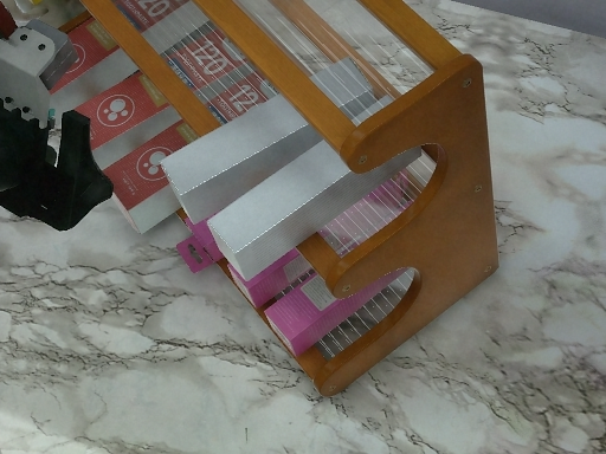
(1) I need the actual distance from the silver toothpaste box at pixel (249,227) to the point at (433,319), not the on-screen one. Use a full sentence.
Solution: In the real scene, the silver toothpaste box at pixel (249,227) and the point at (433,319) are separated by 23.5 cm, point to point.
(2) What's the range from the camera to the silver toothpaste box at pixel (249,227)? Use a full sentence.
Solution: Looking through the camera, the silver toothpaste box at pixel (249,227) is about 82.4 cm away.
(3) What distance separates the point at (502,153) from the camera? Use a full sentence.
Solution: The photo places the point at (502,153) at a depth of 105.5 cm.
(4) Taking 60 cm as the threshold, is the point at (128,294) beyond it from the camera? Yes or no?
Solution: yes
